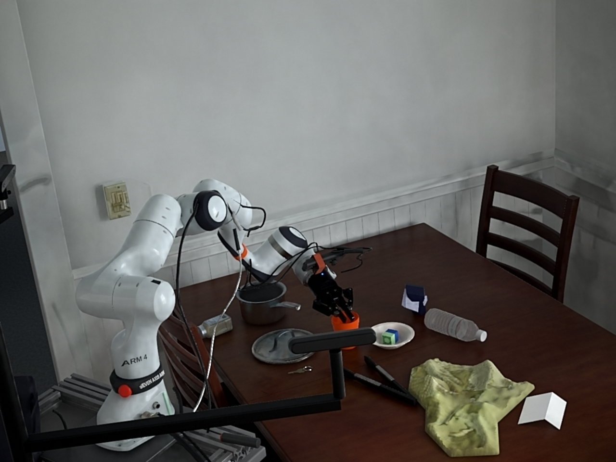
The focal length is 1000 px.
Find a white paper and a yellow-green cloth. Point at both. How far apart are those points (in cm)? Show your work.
White paper: at (545, 409), depth ≈ 246.7 cm
Yellow-green cloth: at (455, 396), depth ≈ 257.8 cm
Gap across the image ≈ 20.7 cm
Depth gap = 257.8 - 246.7 = 11.1 cm
Total distance = sqrt(gap across the image^2 + depth gap^2) = sqrt(20.7^2 + 11.1^2) = 23.5 cm
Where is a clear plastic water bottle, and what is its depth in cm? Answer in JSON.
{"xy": [451, 328], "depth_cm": 284.8}
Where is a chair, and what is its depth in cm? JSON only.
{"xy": [532, 194], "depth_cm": 341.4}
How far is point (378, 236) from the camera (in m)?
3.589
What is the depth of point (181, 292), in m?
3.315
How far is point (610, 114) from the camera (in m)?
3.456
